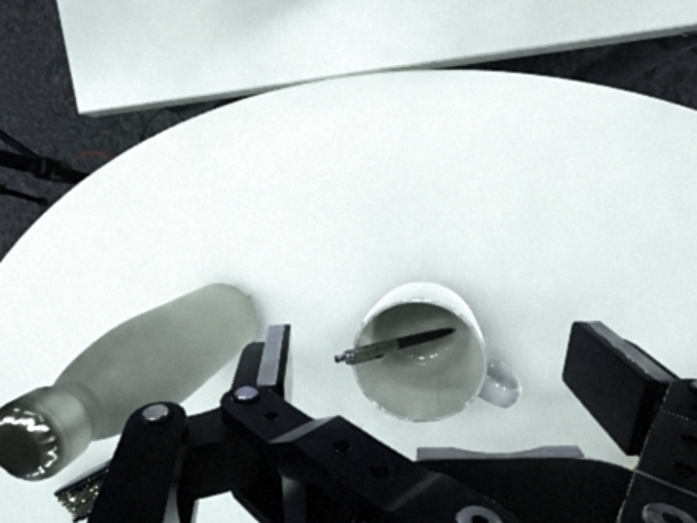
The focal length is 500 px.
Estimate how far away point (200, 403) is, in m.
0.511
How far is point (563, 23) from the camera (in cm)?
36.7
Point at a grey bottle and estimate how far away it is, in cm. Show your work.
Location: (162, 368)
Opposite edges: (135, 316), (185, 399)
Apparent size = sqrt((185 - 135)^2 + (399 - 316)^2) = 97 px
Real size ≈ 6.6 cm
Distance from the camera = focal length * real size / apparent size = 500 * 6.6 / 97 = 34.0 cm
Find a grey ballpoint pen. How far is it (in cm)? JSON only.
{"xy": [416, 339], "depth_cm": 38.4}
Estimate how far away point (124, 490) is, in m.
0.086
